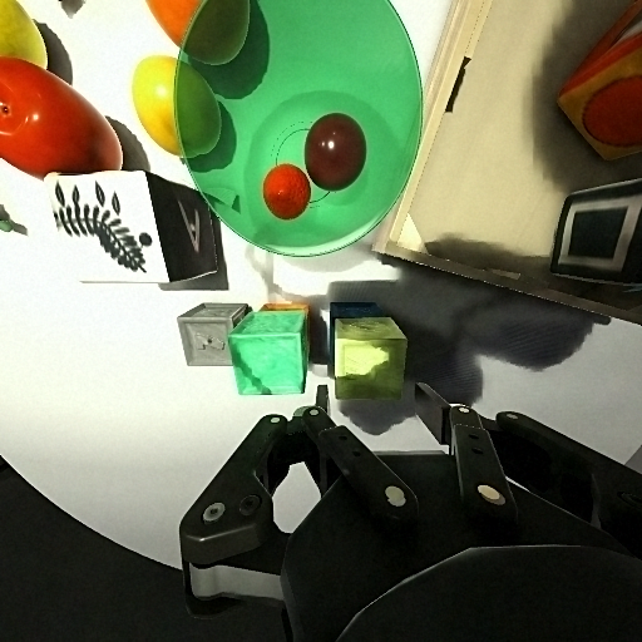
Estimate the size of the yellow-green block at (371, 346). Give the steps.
Actual size ~ 7.3 cm
Endpoints: (371, 317), (371, 399)
Apparent size = 399 - 317 = 82 px
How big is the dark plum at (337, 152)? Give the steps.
Actual size ~ 5.1 cm
Endpoints: (303, 152), (367, 152)
Apparent size = 367 - 303 = 64 px
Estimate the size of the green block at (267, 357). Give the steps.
Actual size ~ 7.4 cm
Endpoints: (267, 310), (267, 394)
Apparent size = 394 - 310 = 84 px
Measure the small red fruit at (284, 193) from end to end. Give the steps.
Actual size ~ 4.2 cm
Endpoints: (269, 209), (304, 173)
Apparent size = sqrt((304 - 269)**2 + (209 - 173)**2) = 50 px
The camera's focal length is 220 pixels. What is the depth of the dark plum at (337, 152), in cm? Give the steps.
Distance from the camera = focal length * actual size / apparent size = 220 * 5.1 / 64 = 17.5 cm
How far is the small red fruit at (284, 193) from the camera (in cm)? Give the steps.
Distance from the camera = focal length * actual size / apparent size = 220 * 4.2 / 50 = 18.5 cm
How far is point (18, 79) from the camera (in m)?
0.142
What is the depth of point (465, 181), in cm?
21.8
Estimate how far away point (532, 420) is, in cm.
10.1
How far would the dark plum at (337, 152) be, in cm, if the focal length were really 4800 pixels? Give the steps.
Distance from the camera = focal length * actual size / apparent size = 4800 * 5.1 / 64 = 382.5 cm
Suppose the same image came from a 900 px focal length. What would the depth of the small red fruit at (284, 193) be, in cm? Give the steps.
Distance from the camera = focal length * actual size / apparent size = 900 * 4.2 / 50 = 75.6 cm
